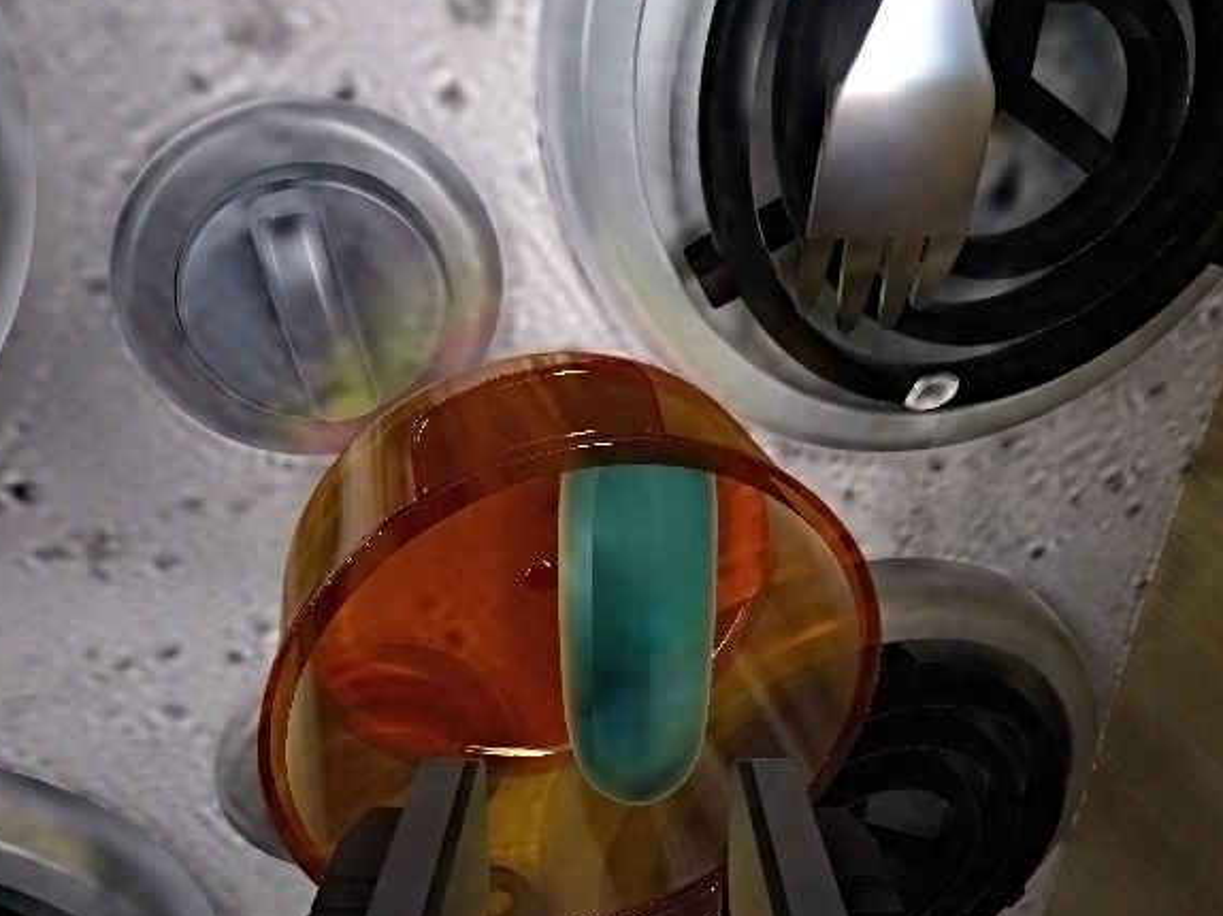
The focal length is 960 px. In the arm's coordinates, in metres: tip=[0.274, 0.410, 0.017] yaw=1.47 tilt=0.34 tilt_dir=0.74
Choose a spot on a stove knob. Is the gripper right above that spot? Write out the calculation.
Stove knob: pixel (295, 301)
Where the gripper would land: (519, 553)
Gap right in the picture ≈ -0.027 m
Gap up in the picture ≈ 0.051 m
Picture right, in the arm's axes = (cos(yaw), sin(yaw)) = (cos(1.47), sin(1.47)) = (0.101, 0.995)
Picture up, in the arm's axes = (-sin(yaw), cos(yaw)) = (-0.995, 0.101)
Move = gap right · picture right + gap up · picture up = -0.027 · (0.101, 0.995) + 0.051 · (-0.995, 0.101) = (-0.053, -0.022) m
Goal = tip + move = (0.274, 0.410) + (-0.053, -0.022) = (0.221, 0.388) m
Length of the move = √((-0.053)² + (-0.022)²) = 0.057 m
Lined up (within 0.02 m)? 0.057 ≥ 0.02, so no
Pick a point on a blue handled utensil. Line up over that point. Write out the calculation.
Blue handled utensil: pixel (934, 107)
Where the gripper would land: (519, 553)
Gap right in the picture ≈ 0.055 m
Gap up in the picture ≈ 0.072 m
Picture right, in the arm's axes = (cos(yaw), sin(yaw)) = (cos(1.47), sin(1.47)) = (0.101, 0.995)
Picture up, in the arm's axes = (-sin(yaw), cos(yaw)) = (-0.995, 0.101)
Move = gap right · picture right + gap up · picture up = 0.055 · (0.101, 0.995) + 0.072 · (-0.995, 0.101) = (-0.066, 0.062) m
Goal = tip + move = (0.274, 0.410) + (-0.066, 0.062) = (0.208, 0.472) m
Length of the move = √((-0.066)² + 0.062²) = 0.091 m
Lined up to begin with (within 0.02 m)? 0.091 ≥ 0.02, so no
